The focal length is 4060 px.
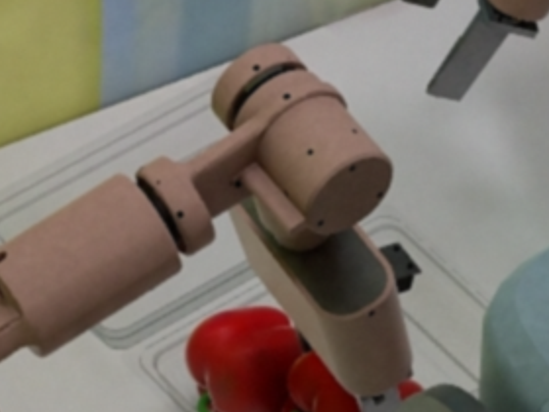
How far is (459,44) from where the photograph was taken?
2.67 meters

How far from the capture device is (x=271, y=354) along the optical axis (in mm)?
2605

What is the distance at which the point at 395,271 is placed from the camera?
2.51 metres

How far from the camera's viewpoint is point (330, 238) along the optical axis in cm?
242.4

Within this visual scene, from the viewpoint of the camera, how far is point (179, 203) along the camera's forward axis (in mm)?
2252

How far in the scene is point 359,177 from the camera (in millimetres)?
2260

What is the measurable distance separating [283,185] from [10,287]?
16.4 cm

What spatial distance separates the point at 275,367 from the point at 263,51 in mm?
361

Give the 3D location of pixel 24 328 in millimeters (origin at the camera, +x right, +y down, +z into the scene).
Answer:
(-137, 67, 2229)

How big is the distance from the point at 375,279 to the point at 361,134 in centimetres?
16.1

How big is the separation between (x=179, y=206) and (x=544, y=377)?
1.142 ft

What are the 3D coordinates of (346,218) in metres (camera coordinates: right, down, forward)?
(0.040, 0.007, 2.279)

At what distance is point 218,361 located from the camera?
2601 millimetres

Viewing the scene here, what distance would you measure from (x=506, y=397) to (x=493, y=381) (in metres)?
0.02

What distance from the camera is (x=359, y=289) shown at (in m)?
2.40

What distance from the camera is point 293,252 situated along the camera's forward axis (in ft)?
7.95

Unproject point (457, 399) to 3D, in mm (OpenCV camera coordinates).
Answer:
(90, 94, 1987)
